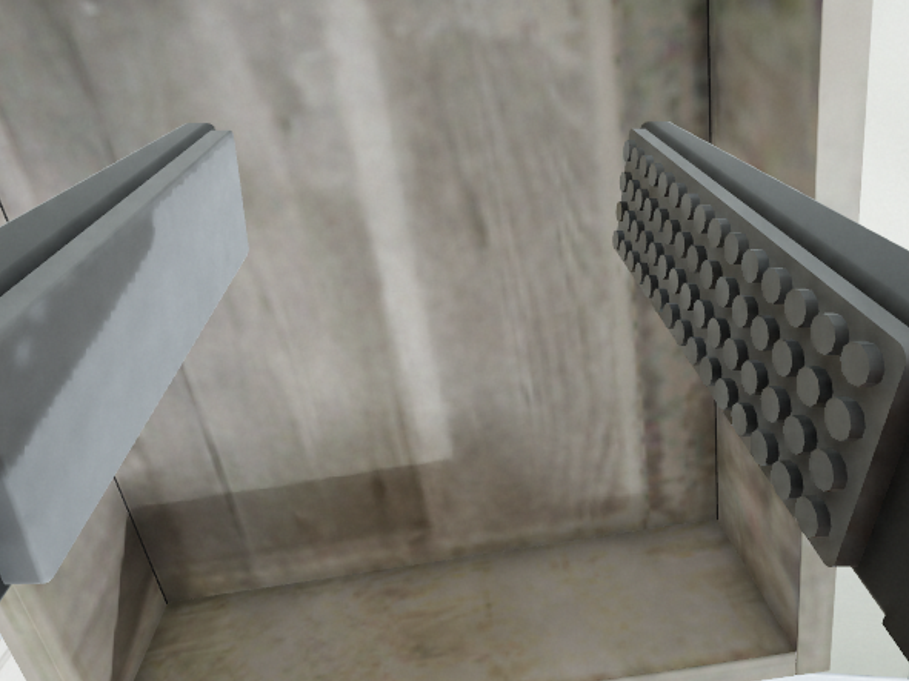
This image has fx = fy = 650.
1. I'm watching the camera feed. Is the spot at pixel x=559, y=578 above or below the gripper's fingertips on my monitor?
below
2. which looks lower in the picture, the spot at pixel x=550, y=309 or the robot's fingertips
the spot at pixel x=550, y=309
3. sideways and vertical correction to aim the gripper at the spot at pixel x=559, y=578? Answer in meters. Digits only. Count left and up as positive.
(-0.055, -0.208)
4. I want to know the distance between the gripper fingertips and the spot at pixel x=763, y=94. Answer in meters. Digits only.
0.134
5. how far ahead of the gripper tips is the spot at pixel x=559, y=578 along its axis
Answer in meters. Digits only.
0.093
